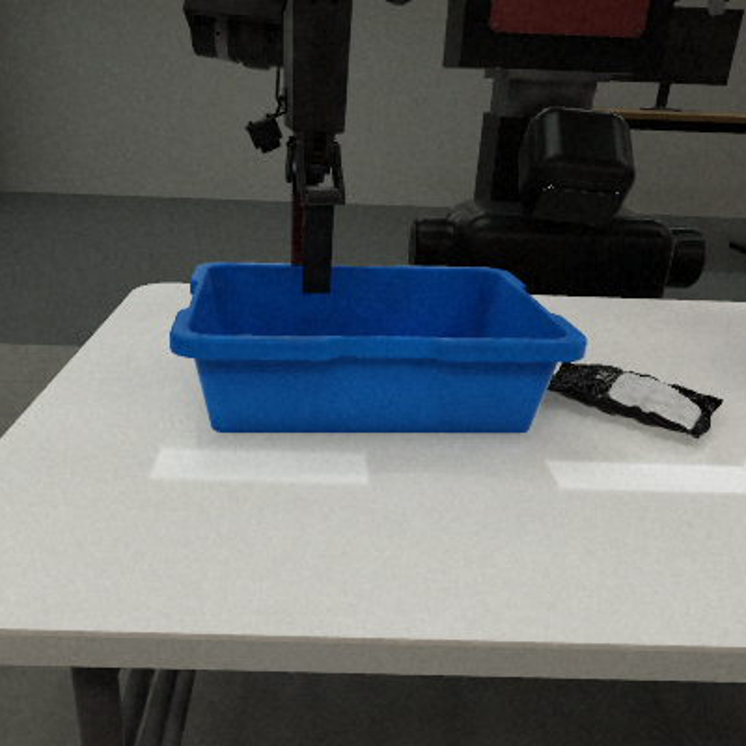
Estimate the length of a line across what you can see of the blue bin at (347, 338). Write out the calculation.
Physical size ≈ 30.3 cm
Edges: (169, 347), (585, 347)
Apparent size = 585 − 169 = 416 px
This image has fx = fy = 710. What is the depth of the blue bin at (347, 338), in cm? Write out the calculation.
Depth = focal length × physical size ÷ apparent size = 710 × 30.3 ÷ 416 = 51.7 cm
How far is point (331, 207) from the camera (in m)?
0.551
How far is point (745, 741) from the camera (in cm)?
97.7
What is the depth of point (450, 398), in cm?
55.4
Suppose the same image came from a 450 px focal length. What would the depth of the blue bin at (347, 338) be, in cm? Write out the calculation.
Depth = focal length × physical size ÷ apparent size = 450 × 30.3 ÷ 416 = 32.8 cm
